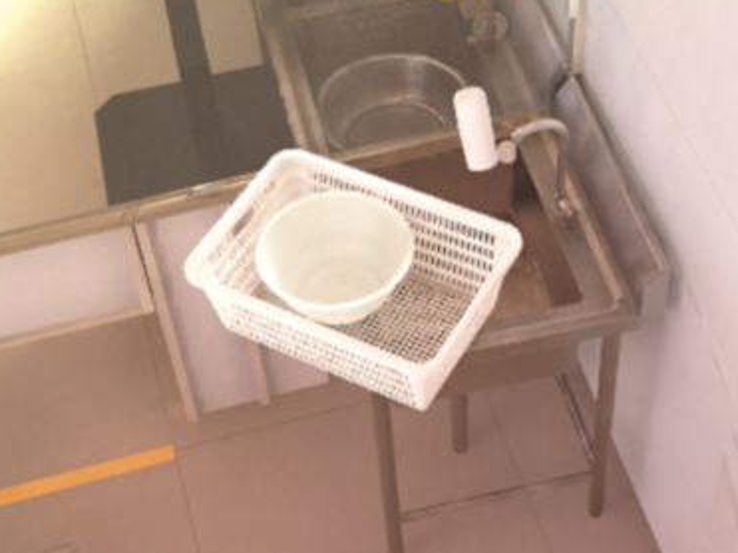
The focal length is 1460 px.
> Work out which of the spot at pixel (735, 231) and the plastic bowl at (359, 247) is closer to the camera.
The spot at pixel (735, 231).
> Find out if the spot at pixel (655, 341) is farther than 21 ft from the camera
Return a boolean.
False
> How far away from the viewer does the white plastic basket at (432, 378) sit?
About 8.7 ft.
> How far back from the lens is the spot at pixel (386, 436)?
About 9.9 ft.
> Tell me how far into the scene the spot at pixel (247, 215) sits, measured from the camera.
About 10.6 ft.
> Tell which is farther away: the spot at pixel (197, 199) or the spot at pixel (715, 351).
The spot at pixel (197, 199).
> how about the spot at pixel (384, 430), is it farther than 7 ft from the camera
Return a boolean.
True
